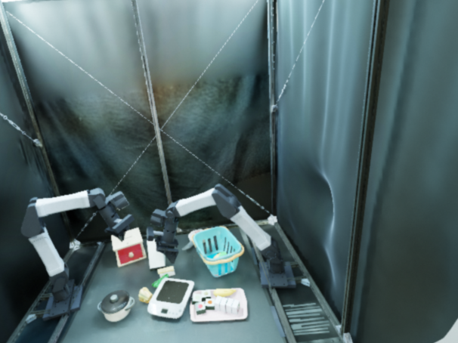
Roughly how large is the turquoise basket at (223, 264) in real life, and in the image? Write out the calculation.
Real size: about 24.0 cm
Opposite edges: (206, 229), (234, 270)
Size in pixels = sqrt((234 - 206)^2 + (270 - 229)^2) = 50 px
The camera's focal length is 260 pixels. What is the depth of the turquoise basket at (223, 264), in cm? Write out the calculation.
Distance from the camera = focal length * real size / size in pixels = 260 * 24.0 / 50 = 124.8 cm
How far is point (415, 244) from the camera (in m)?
0.604
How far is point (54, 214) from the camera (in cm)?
137.6
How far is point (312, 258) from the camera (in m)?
1.245
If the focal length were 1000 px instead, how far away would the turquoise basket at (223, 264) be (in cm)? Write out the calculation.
Distance from the camera = focal length * real size / size in pixels = 1000 * 24.0 / 50 = 480.0 cm
